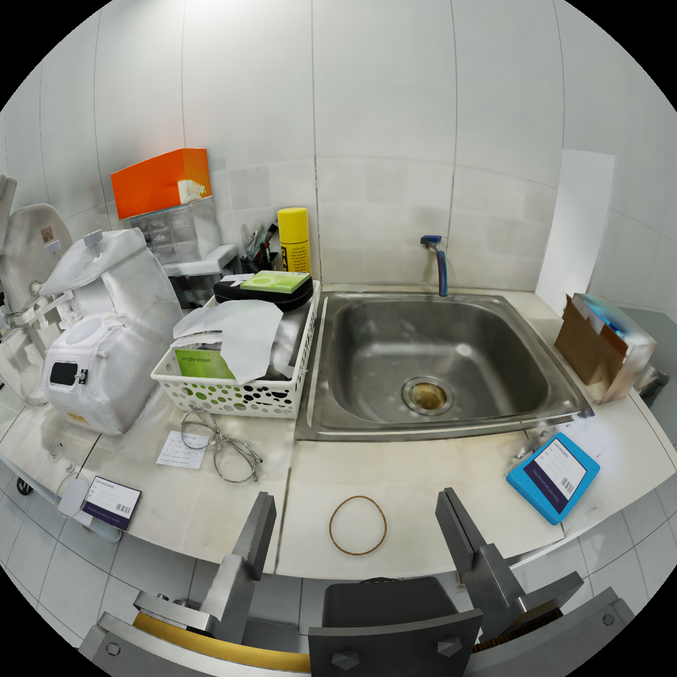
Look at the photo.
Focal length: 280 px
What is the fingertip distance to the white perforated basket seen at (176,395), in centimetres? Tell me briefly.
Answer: Around 33.7 centimetres, I'd say.
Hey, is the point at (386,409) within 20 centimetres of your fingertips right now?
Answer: nope
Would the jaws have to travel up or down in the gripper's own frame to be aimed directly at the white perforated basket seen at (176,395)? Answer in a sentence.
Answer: To aim directly at the white perforated basket seen at (176,395), the end effector must shift, in its own frame, down.
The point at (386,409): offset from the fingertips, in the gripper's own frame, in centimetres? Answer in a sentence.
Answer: The TCP reaches the point at (386,409) after a tool-frame translation of 8.6 centimetres to the right, 13.8 centimetres down and 40.5 centimetres forward.
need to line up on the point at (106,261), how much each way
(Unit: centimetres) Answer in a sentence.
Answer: 32.2 centimetres to the left and 15.2 centimetres up should do it.
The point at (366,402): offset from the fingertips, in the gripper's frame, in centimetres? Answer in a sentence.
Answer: The TCP reaches the point at (366,402) after a tool-frame translation of 4.7 centimetres to the right, 12.8 centimetres down and 41.8 centimetres forward.
